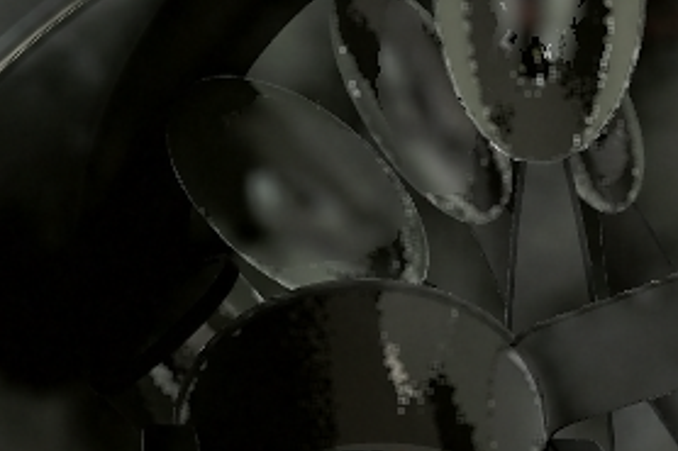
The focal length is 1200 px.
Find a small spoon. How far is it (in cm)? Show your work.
Location: (471, 79)
Edges: (362, 119), (638, 50)
Apparent span = sqrt((638 - 362)^2 + (119 - 50)^2) = 284 px
Physical span ≈ 4.1 cm
Depth = focal length * physical span / apparent span = 1200 * 4.1 / 284 = 17.3 cm
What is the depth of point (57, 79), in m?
0.134
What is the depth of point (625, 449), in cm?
20.0
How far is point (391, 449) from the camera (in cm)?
13.5
